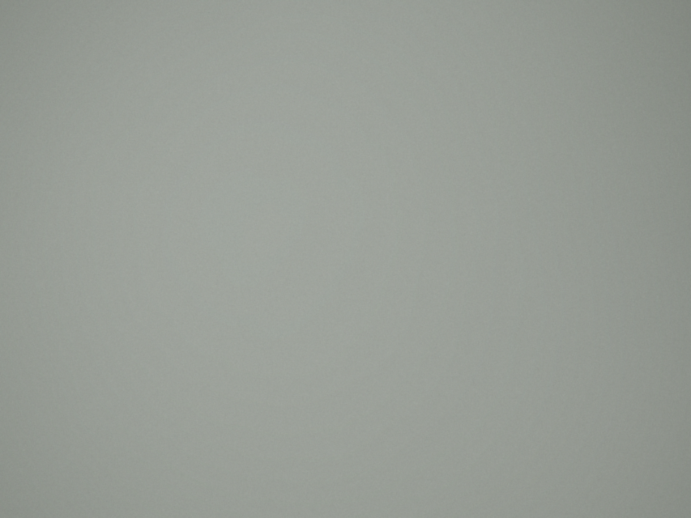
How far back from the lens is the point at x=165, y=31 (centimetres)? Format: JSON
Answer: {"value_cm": 78.6}
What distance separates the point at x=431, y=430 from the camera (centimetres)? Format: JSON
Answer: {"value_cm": 89.4}
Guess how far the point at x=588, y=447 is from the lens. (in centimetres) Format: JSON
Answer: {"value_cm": 92.9}
